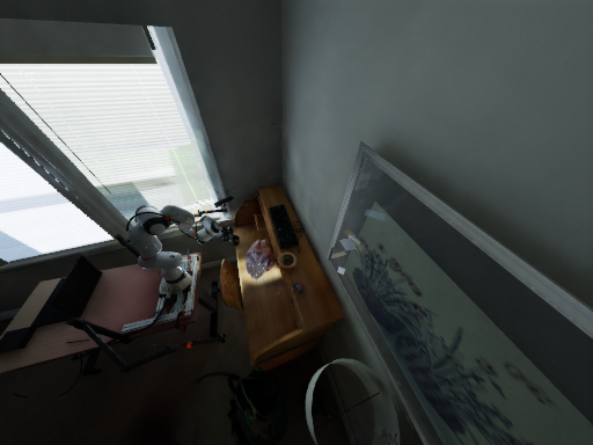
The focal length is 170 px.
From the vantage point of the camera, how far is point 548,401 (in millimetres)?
269

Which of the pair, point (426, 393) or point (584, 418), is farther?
point (426, 393)

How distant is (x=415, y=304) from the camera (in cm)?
47.9

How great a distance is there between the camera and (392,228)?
497mm

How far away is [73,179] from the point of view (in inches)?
46.08

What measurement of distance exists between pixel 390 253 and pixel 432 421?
513mm

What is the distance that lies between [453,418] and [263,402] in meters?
1.28

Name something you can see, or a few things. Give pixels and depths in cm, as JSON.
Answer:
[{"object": "black keyboard", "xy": [280, 231], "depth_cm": 129.2}]

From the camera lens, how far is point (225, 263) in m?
1.55

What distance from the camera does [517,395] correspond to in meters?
0.31

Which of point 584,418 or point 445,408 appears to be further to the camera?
point 445,408

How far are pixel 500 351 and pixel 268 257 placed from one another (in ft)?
4.62

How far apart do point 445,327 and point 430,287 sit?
92mm

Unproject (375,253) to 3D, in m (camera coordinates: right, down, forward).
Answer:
(0.271, 0.105, 0.593)

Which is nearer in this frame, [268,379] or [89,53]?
[89,53]

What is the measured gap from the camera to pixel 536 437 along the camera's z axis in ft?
0.96

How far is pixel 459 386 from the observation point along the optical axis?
1.339ft

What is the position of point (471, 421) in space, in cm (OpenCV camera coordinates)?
(40.2, 45.5, 39.7)
